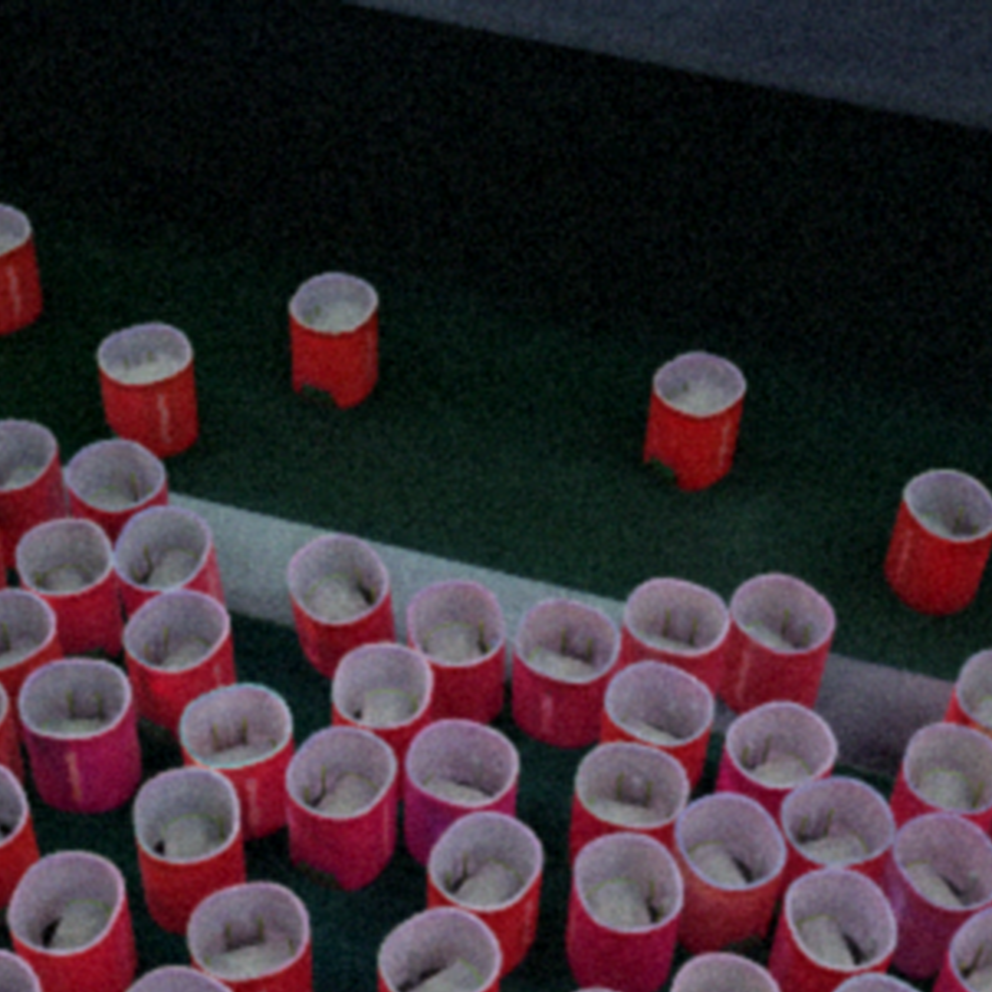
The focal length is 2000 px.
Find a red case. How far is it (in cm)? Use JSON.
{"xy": [333, 622], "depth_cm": 57.0}
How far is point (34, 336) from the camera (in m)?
0.710
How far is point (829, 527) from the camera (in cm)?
66.2
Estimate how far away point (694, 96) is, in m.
0.827
